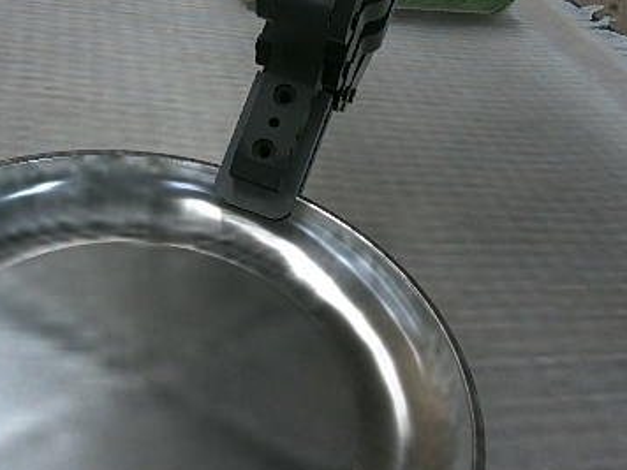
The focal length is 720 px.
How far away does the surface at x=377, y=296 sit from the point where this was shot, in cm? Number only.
18.7
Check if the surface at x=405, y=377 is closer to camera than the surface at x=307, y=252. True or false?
True
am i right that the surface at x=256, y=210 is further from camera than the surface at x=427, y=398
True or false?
True
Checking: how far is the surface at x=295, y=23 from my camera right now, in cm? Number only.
17.7
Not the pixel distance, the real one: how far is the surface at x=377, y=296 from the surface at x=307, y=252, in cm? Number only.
2.4
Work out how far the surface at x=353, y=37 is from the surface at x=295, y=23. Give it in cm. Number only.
2.0
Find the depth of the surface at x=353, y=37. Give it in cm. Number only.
19.0
